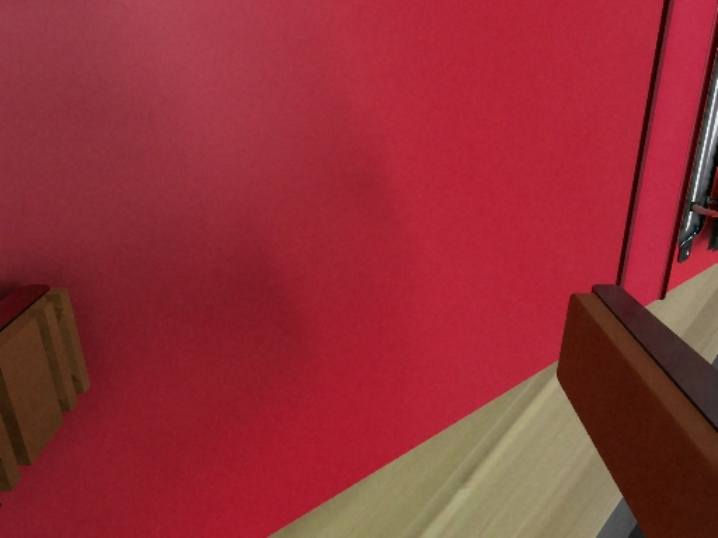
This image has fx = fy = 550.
Prompt: How far does the spot at pixel (537, 105) lie from the point of view of this shot? I need it in cm.
Response: approximately 15.4cm

Prompt: Say how much deeper the spot at pixel (536, 257) sits than the spot at pixel (96, 27). I need it in cm.
Response: approximately 9.6cm

Prompt: Tell me how far into the scene the spot at pixel (644, 35) sits, measured from the camera. I need it in cm.
Response: approximately 18.2cm

Prompt: Range to the spot at pixel (321, 392)? I need it in cm.
Response: approximately 12.9cm

Prompt: How far does the camera sit from the spot at pixel (539, 376)? I need it in cm.
Response: approximately 21.0cm

Prompt: Give an estimate of the distance between the spot at pixel (321, 392) and the spot at pixel (96, 27). I need it in cm.
Response: approximately 8.6cm

Prompt: At what distance from the camera does the spot at pixel (86, 69) appear? I need it in cm.
Response: approximately 8.0cm

